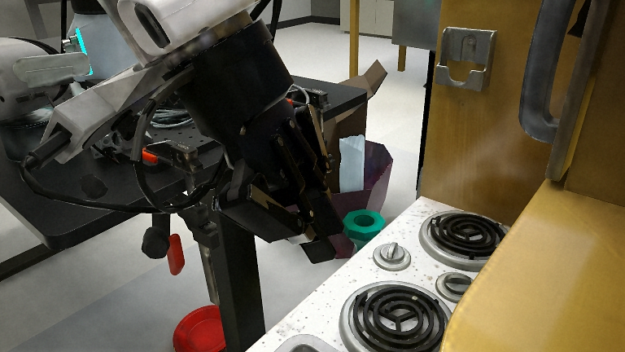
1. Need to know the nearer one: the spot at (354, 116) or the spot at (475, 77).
Should be the spot at (475, 77).
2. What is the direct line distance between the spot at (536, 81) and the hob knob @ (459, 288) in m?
approx 0.316m
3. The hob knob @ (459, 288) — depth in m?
Maybe 0.527m.
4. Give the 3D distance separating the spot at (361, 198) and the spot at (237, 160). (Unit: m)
Looks like 1.117m.
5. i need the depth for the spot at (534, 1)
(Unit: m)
Close to 0.522m.
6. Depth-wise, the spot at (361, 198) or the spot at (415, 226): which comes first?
The spot at (415, 226) is nearer.
